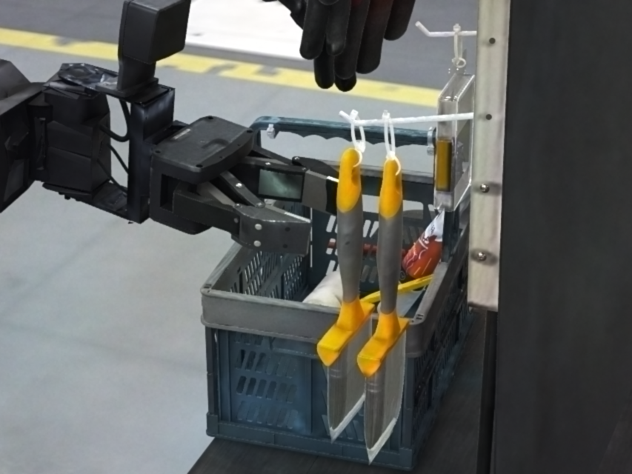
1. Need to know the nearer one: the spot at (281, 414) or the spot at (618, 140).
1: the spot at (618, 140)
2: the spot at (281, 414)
1
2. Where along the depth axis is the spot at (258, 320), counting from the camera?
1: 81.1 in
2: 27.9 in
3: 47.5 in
3
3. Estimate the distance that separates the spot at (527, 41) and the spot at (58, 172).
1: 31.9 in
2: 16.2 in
2
